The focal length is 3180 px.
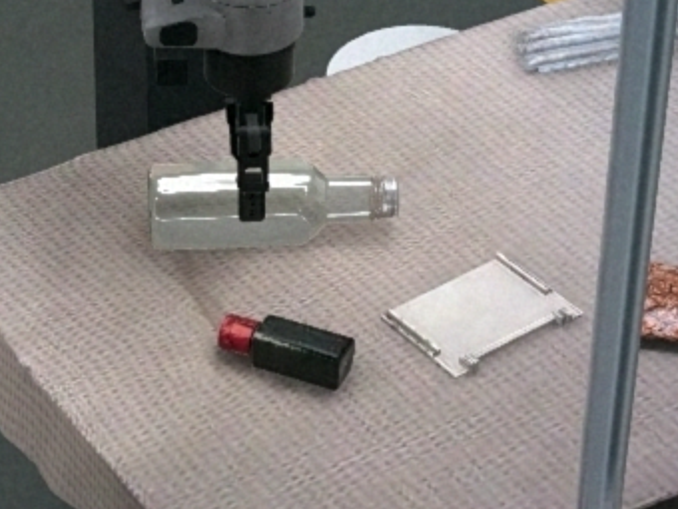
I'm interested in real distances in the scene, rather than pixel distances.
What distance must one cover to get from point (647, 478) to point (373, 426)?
217 mm

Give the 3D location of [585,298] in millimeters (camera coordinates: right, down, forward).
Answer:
(204, 36, 2652)

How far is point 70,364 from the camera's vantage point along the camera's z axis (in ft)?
8.426

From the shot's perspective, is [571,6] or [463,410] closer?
[463,410]

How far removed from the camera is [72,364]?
101.11 inches

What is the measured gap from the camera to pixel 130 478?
2.461 m

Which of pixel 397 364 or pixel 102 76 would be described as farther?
pixel 102 76

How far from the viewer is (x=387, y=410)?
2.532 meters

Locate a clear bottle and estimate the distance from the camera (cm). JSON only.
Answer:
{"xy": [184, 216], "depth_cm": 266.4}

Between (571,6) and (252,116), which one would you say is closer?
(252,116)

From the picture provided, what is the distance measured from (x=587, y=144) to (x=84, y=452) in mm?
583

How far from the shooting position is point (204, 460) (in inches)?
97.62

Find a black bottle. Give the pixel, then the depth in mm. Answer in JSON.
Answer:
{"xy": [332, 350], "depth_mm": 2535}

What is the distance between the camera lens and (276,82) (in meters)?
2.585

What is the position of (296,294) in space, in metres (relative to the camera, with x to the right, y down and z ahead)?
(-0.036, 0.033, 2.647)

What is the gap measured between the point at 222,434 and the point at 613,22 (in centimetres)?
66.3

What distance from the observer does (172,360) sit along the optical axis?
2.574 meters

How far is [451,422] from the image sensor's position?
2.523 metres

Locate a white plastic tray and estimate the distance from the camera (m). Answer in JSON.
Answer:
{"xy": [479, 324], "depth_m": 2.617}

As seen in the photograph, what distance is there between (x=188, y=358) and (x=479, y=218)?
31.1 cm
